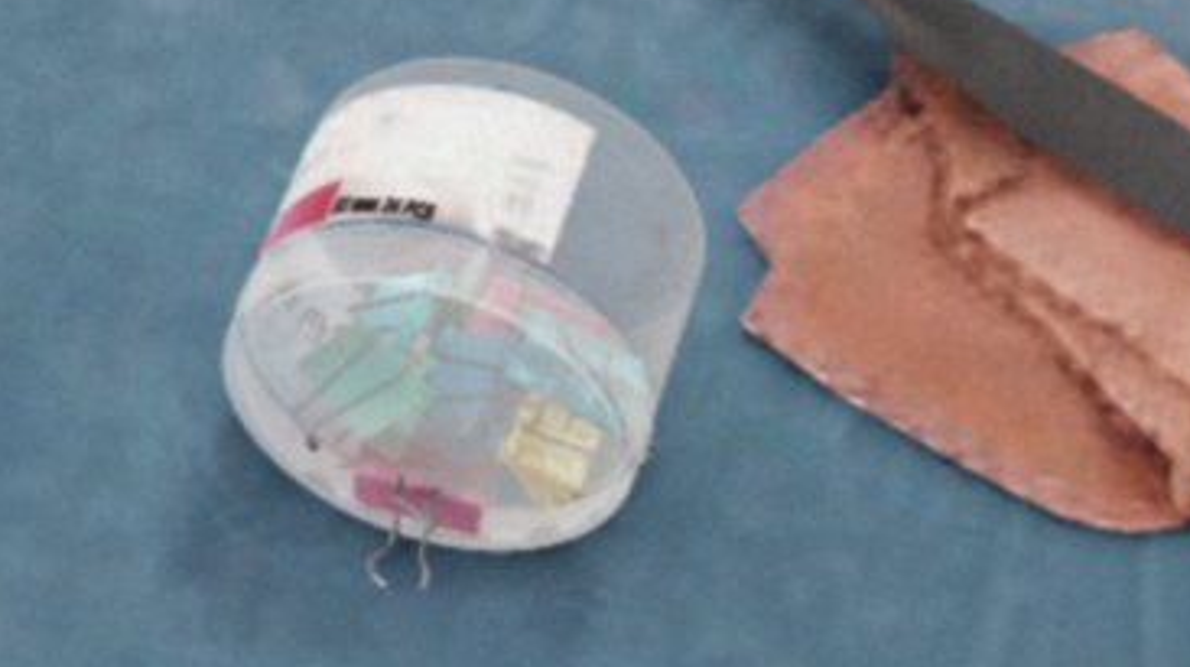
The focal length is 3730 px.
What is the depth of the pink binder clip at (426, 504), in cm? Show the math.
Real size: about 3.2 cm
Edge pixels: (354, 481), (480, 521)
Size in the image = sqrt((480 - 354)^2 + (521 - 481)^2) = 132 px
Depth = focal length * real size / size in the image = 3730 * 3.2 / 132 = 90.4 cm
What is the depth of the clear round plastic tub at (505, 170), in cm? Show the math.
Real size: about 9.7 cm
Edge pixels: (312, 134), (698, 280)
Size in the image = sqrt((698 - 312)^2 + (280 - 134)^2) = 413 px
Depth = focal length * real size / size in the image = 3730 * 9.7 / 413 = 87.6 cm
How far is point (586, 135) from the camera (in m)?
0.87
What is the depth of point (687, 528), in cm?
91.8
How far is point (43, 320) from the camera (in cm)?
94.7
